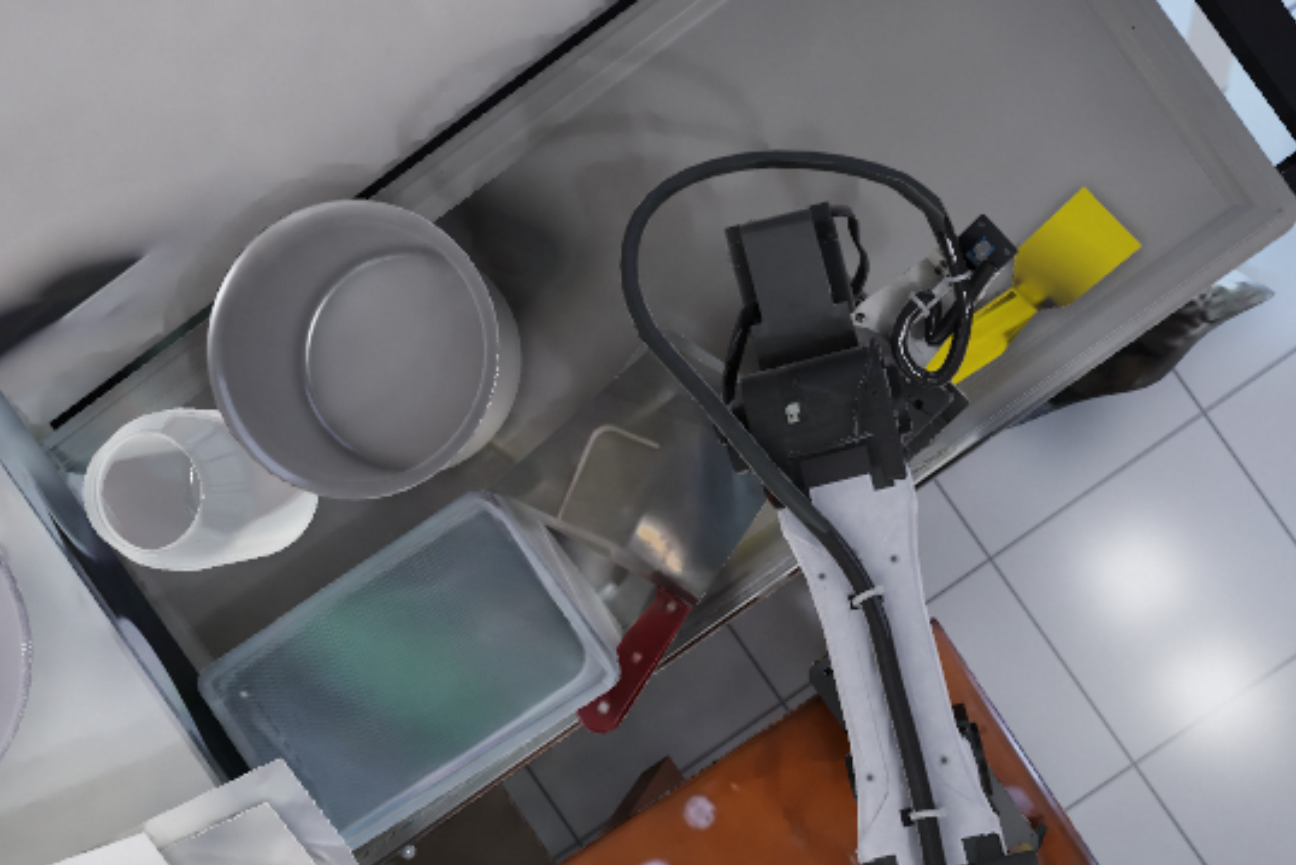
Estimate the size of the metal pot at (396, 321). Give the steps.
Actual size ≈ 19.6 cm
Edge pixels: (248, 244), (463, 459)
Size in pixels = √((463 − 248)² + (459 − 244)²) = 304 px
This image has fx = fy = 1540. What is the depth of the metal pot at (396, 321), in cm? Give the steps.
Depth = focal length × actual size / size in pixels = 1540 × 19.6 / 304 = 99.3 cm
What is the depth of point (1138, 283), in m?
1.057
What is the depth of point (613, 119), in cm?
108.6
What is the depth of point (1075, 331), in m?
1.059
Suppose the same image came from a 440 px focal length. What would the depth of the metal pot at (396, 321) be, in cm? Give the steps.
Depth = focal length × actual size / size in pixels = 440 × 19.6 / 304 = 28.4 cm
